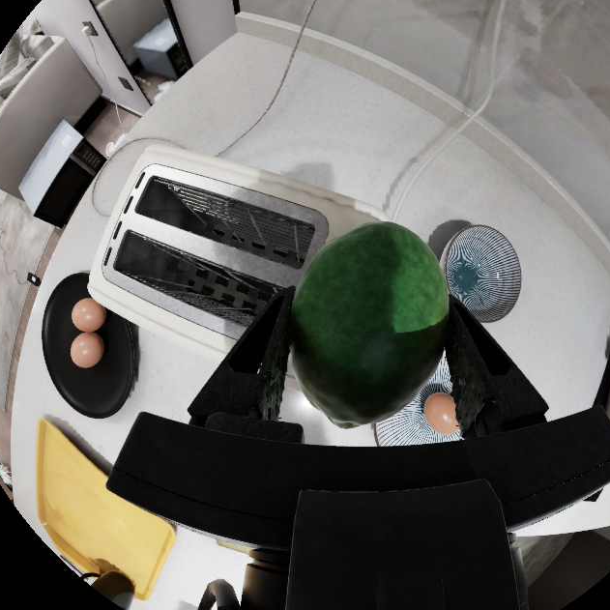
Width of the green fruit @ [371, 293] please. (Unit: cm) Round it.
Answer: 5
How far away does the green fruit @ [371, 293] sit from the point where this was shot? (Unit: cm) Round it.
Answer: 8
